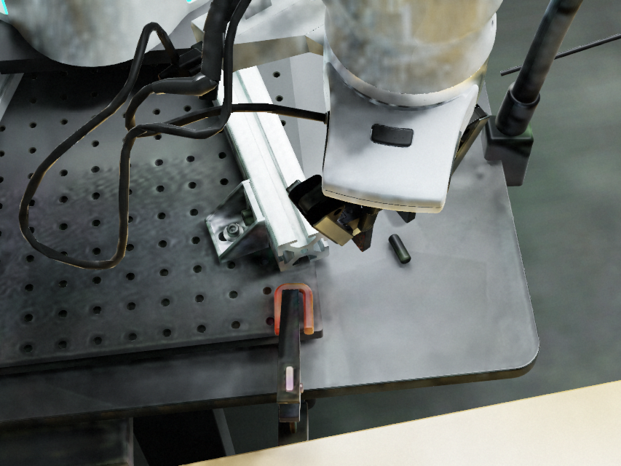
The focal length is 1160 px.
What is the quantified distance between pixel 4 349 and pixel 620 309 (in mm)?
1087

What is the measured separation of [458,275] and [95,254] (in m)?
0.280

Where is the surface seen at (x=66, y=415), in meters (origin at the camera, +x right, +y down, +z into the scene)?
(-0.175, 0.131, 0.838)

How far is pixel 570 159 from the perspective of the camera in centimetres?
183.5

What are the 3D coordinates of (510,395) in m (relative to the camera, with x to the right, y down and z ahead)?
(0.284, 0.231, 1.641)

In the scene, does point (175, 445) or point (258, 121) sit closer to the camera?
point (258, 121)

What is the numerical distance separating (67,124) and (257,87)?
0.164 m

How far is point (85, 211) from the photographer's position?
2.991 feet

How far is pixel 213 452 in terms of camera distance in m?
1.164

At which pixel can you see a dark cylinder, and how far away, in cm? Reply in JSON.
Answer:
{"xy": [398, 244], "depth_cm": 88.8}

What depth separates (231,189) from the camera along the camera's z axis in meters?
0.916

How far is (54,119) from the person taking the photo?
959 mm

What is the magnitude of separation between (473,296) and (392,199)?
30.9cm

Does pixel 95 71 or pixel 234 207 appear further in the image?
pixel 95 71

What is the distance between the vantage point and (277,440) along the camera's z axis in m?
1.624

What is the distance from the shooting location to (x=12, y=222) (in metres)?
0.909

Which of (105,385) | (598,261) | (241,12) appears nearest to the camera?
(241,12)

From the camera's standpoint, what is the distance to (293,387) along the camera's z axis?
79.1 centimetres
